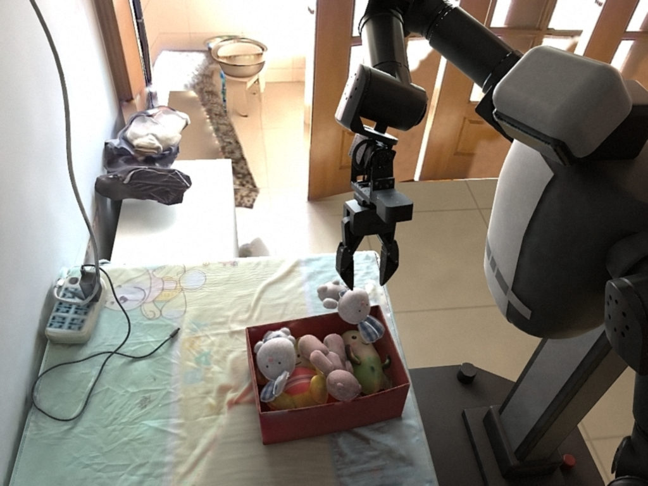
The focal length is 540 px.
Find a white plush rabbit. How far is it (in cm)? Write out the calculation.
Pixel: (352, 302)
Edge pixels: (324, 282), (384, 331)
Apparent span = √((384 - 324)² + (331 - 282)²) = 77 px
Actual span ≈ 15.8 cm
Distance from the camera = focal length · actual span / apparent span = 540 · 15.8 / 77 = 110.8 cm
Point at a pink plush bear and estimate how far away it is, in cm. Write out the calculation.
Pixel: (335, 374)
Edge pixels: (314, 336), (357, 395)
Apparent span = √((357 - 314)² + (395 - 336)²) = 73 px
Actual span ≈ 14.4 cm
Distance from the camera = focal length · actual span / apparent span = 540 · 14.4 / 73 = 106.5 cm
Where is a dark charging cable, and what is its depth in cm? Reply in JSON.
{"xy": [45, 413], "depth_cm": 104.5}
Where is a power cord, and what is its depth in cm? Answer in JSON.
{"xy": [68, 142], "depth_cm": 97.7}
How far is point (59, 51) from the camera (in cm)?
138.7
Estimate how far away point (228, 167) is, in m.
1.92
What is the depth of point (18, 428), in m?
1.05
